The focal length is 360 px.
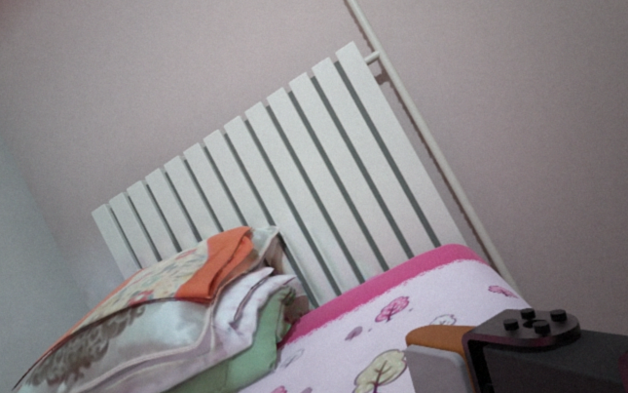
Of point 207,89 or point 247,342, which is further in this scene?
point 207,89

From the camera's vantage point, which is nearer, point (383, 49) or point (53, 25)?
point (383, 49)

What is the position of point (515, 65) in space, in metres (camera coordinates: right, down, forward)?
(0.581, -0.374, 1.024)

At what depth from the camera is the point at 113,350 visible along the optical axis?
68.1cm

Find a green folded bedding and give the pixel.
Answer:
[207,386]

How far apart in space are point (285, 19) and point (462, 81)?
59.1 cm

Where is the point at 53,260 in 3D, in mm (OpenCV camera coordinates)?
(-957, 239, 1401)

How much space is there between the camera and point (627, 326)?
95.8 centimetres

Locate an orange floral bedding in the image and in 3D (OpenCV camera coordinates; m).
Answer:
[205,255], at (-0.255, 0.140, 0.881)

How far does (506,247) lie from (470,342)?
42.49 inches

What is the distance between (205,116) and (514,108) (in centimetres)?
97.8

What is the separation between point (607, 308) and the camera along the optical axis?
0.970 m

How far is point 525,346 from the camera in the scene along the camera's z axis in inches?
3.48

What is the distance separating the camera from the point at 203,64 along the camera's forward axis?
1.275 m

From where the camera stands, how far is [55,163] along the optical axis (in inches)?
56.69

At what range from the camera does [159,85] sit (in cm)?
132.0

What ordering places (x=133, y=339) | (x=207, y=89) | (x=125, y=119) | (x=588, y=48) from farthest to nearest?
(x=125, y=119) → (x=207, y=89) → (x=588, y=48) → (x=133, y=339)

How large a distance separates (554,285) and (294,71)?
1022mm

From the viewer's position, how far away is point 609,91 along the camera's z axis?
962mm
